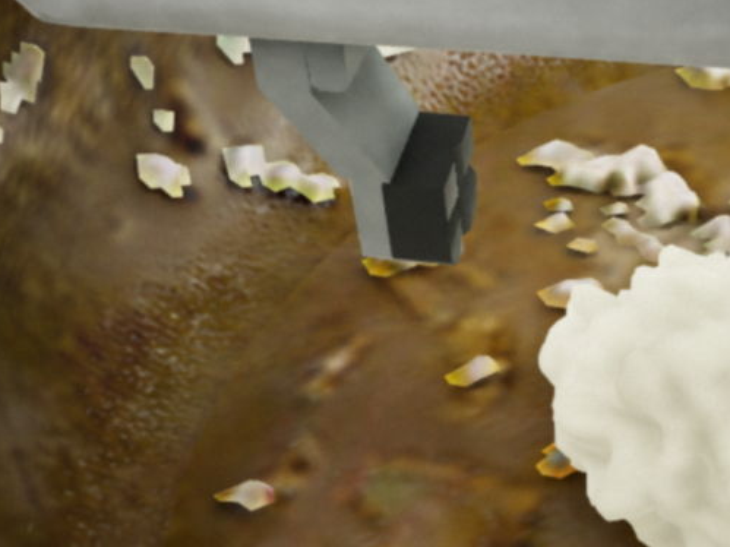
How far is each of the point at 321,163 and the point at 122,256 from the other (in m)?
0.059

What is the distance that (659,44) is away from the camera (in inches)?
7.97

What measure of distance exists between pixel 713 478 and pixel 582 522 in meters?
0.040

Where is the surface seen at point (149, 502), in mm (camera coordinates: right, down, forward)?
(-44, 47, 338)

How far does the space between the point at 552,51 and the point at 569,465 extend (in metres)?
0.139

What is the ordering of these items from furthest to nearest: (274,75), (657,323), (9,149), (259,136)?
(259,136) > (9,149) > (657,323) > (274,75)

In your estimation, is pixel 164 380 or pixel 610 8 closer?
pixel 610 8

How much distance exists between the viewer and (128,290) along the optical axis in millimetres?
372

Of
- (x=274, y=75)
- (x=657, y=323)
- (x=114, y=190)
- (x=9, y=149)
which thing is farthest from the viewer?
(x=114, y=190)

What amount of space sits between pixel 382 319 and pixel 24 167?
8.5cm

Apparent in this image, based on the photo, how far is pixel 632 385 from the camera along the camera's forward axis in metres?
0.298

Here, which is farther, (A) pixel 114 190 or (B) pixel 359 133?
(A) pixel 114 190

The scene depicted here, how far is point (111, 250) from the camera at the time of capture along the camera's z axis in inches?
14.70

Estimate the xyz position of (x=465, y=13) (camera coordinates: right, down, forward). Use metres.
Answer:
(0.013, -0.032, 0.206)

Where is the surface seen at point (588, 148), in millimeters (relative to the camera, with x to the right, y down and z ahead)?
(55, -31, 405)

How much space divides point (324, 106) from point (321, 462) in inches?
4.88

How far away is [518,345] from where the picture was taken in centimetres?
35.8

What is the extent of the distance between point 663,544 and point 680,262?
5.4 centimetres

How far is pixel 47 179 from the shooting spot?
36.2 cm

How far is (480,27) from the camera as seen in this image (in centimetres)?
20.8

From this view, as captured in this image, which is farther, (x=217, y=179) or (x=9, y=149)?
(x=217, y=179)

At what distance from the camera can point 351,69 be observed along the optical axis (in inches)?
9.07

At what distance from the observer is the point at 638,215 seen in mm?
385
